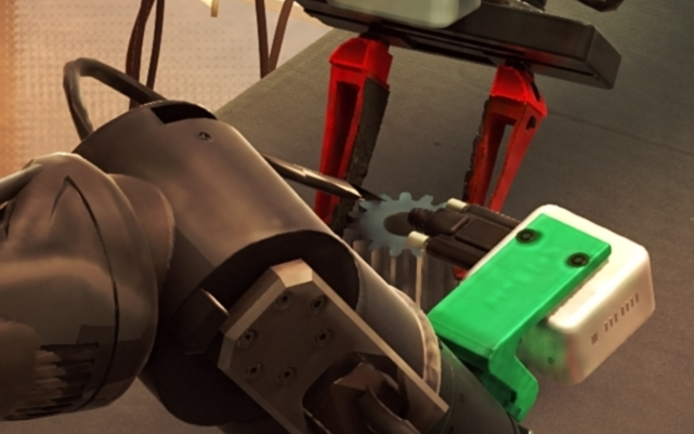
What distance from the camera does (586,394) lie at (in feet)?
4.637

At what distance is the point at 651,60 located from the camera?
163.0cm

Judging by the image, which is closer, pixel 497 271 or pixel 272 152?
pixel 497 271

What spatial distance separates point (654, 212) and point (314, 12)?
200 mm

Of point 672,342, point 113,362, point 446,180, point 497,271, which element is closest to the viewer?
point 113,362

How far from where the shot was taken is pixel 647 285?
1166 millimetres

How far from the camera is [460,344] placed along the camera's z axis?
1137mm

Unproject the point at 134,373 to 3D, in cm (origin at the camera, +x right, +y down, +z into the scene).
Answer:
(-5.2, 3.9, 99.2)

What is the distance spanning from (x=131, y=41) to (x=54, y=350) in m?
1.510

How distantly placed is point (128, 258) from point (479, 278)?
19.4cm

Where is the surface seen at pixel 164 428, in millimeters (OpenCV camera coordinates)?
(-63, 73, 1389)

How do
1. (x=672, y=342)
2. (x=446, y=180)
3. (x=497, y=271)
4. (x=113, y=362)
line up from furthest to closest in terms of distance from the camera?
(x=446, y=180) → (x=672, y=342) → (x=497, y=271) → (x=113, y=362)

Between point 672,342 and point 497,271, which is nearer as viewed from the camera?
point 497,271

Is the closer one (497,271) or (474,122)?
(497,271)

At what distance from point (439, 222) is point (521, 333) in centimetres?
6.3

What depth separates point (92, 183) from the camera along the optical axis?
3.249 ft

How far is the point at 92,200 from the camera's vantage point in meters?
0.986

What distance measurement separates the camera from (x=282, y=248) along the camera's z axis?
100.4 centimetres

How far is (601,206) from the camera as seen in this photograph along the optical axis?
152.8 centimetres

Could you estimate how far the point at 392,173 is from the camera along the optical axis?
1545 millimetres

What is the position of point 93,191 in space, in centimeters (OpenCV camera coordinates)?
(-6.2, -0.6, 98.8)

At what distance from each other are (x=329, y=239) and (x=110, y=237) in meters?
0.062
